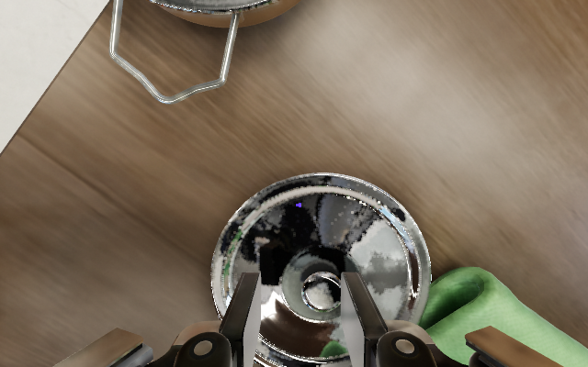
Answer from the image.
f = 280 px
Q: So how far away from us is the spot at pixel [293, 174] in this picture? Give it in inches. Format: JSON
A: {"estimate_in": 4.8}
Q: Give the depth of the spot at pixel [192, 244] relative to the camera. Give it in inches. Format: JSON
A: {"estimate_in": 4.9}
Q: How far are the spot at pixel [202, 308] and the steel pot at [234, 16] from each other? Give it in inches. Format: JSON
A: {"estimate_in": 4.8}
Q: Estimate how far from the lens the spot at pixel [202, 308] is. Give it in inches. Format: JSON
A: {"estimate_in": 5.1}
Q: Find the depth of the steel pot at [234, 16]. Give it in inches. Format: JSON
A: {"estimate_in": 3.3}
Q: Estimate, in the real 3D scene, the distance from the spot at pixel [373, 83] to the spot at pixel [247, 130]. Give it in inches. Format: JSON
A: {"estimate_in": 2.2}
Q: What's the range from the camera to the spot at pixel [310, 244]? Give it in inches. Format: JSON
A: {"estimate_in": 4.8}
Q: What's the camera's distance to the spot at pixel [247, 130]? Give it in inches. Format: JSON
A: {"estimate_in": 4.6}
